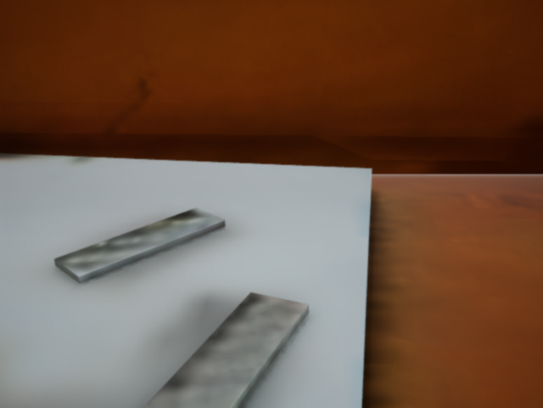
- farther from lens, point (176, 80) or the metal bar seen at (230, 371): point (176, 80)
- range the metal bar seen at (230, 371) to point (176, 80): 8.6in
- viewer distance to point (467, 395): 6.4in
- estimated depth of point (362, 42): 13.2in
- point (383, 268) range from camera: 8.9in
